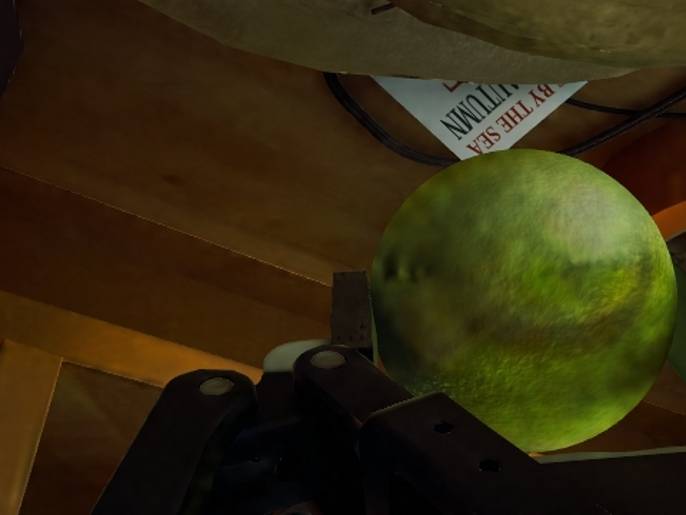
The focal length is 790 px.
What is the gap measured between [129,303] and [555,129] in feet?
0.783

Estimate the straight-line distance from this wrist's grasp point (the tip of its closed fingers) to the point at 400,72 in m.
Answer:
0.112

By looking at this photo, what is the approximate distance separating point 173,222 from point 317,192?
7.8cm

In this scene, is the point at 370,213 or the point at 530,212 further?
the point at 370,213

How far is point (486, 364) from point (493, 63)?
16.6cm

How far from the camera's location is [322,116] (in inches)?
14.83

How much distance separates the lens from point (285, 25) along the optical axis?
0.254 m

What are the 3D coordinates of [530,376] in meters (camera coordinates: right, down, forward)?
(0.032, 0.021, 0.135)

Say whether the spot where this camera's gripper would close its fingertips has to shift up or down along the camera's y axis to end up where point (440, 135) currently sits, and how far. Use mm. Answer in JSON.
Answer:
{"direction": "up", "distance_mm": 56}

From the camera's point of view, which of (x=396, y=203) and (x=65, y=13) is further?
(x=396, y=203)

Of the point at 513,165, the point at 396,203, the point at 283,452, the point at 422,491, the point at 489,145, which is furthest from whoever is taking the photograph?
the point at 396,203

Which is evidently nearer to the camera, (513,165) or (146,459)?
(146,459)

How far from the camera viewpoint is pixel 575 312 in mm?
132

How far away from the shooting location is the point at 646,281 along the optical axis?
138 mm

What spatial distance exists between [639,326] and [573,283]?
1.5cm

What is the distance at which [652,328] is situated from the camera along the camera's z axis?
0.456ft

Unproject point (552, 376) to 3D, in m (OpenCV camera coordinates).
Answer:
(0.036, 0.021, 0.135)

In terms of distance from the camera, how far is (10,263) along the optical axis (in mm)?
400

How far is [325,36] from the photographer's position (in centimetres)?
25.6

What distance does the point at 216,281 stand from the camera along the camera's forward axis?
1.496 ft

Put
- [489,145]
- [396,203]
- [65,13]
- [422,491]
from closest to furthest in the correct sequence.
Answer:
[422,491] → [489,145] → [65,13] → [396,203]

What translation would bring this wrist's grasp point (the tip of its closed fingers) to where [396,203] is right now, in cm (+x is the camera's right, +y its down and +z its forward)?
(-0.7, -3.7, 25.1)

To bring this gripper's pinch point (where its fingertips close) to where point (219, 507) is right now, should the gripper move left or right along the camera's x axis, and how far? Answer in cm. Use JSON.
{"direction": "left", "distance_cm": 5.5}

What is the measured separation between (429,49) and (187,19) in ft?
0.265

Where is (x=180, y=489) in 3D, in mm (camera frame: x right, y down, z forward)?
(-19, 28, 95)

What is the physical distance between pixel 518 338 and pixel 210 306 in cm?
33.6

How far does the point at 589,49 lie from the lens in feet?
0.499
